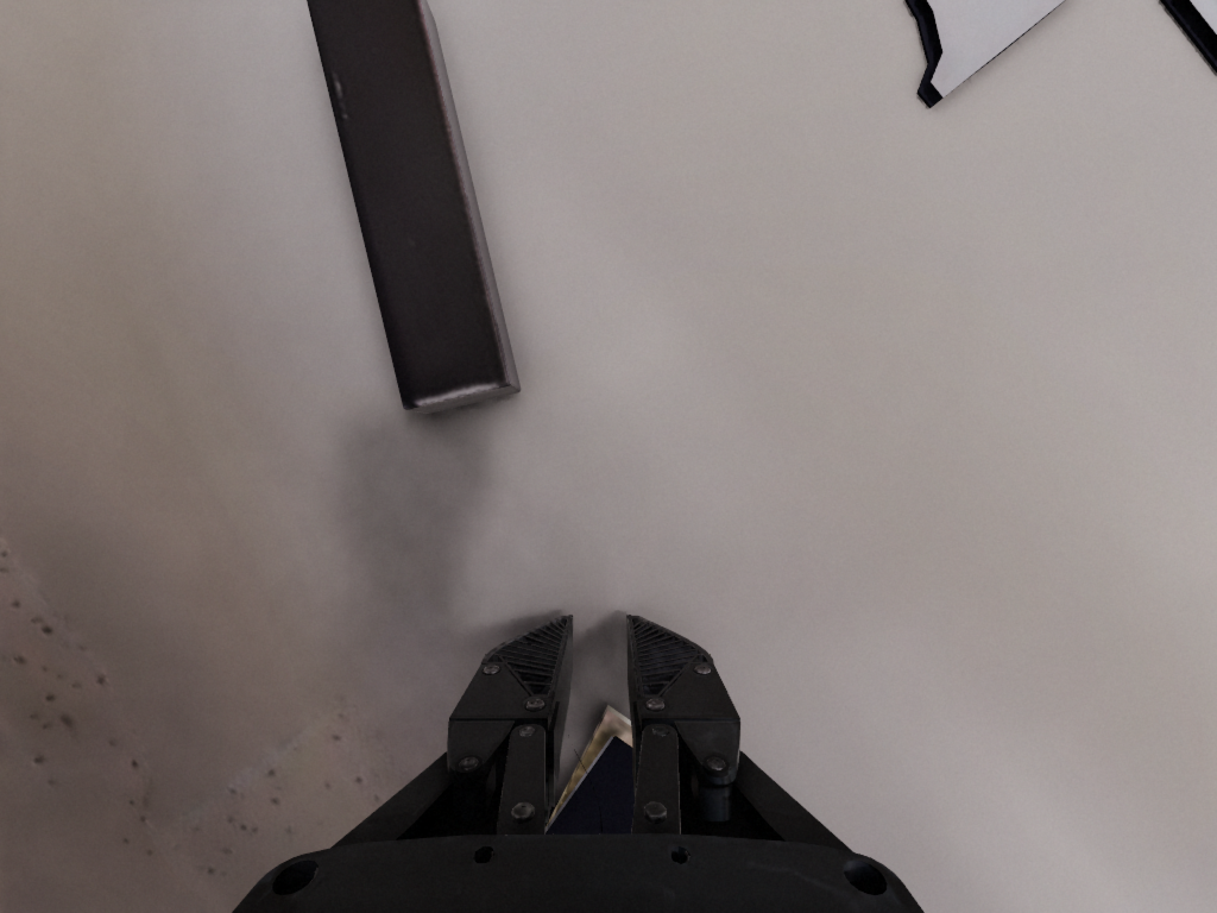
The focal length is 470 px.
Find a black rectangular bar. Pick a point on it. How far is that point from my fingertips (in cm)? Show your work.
Where the fingertips would meet: at (600, 647), depth ≈ 18.2 cm
Black rectangular bar: at (456, 274), depth ≈ 17.2 cm
Forward = object depth - fingertip depth = 17.2 - 18.2 = -1.0 cm
Right of the fingertips ≈ -5.2 cm
Down from the fingertips ≈ -14.1 cm
Straight-line distance = √(forward² + right² + down²) = √((-1.0)² + (-5.2)² + (-14.1)²) = 15.1 cm
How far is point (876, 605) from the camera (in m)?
0.197
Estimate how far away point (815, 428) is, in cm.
19.5
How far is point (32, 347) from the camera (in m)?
0.196
